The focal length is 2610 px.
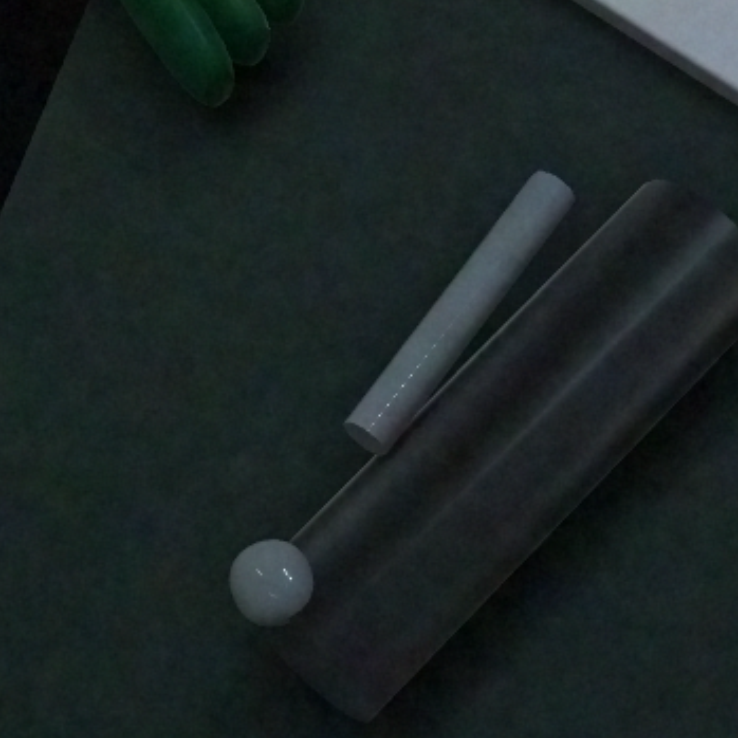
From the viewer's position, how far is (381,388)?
0.385m

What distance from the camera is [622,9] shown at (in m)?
0.437

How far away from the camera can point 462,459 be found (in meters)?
0.381

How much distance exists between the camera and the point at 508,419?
0.383 metres

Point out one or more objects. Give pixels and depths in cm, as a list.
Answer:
- dark grey cylinder [703,280]: 39.4 cm

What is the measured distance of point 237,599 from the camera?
0.373 meters

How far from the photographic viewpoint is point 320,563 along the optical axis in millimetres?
376
